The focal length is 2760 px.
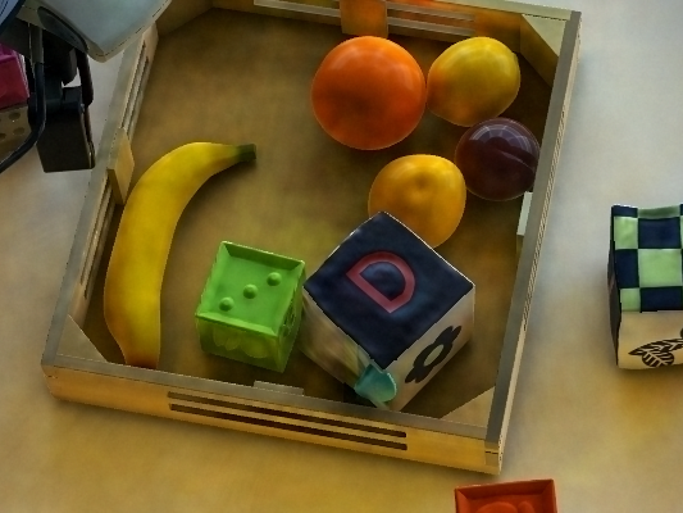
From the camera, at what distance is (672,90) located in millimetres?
1790

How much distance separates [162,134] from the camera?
1788 mm

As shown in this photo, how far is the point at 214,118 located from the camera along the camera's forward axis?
5.877 feet

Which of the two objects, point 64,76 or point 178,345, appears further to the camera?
point 178,345

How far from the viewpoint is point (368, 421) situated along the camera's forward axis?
64.73 inches

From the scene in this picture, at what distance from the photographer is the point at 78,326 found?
5.640 ft

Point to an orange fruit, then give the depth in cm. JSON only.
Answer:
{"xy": [385, 90], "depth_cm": 172.1}

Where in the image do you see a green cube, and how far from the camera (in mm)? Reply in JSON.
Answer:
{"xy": [231, 304], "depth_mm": 1677}

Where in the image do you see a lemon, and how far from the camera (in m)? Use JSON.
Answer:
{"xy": [490, 72], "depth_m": 1.736}

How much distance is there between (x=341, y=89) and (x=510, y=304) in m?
0.176

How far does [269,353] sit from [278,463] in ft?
0.223

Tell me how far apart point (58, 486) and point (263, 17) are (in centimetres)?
34.8

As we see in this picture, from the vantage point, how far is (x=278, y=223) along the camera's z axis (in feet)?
5.763

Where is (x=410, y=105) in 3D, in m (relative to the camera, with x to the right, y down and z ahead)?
(0.043, -0.094, 1.732)

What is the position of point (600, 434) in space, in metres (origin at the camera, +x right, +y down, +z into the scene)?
(0.158, 0.109, 1.690)

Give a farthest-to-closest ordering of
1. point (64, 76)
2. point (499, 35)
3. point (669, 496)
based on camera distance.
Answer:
1. point (499, 35)
2. point (669, 496)
3. point (64, 76)

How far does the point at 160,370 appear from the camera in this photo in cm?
171.7

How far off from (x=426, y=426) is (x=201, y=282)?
191mm

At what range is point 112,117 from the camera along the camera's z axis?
1.740 m

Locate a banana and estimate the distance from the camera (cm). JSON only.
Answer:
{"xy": [148, 230], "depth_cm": 172.2}

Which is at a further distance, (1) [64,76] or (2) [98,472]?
(2) [98,472]
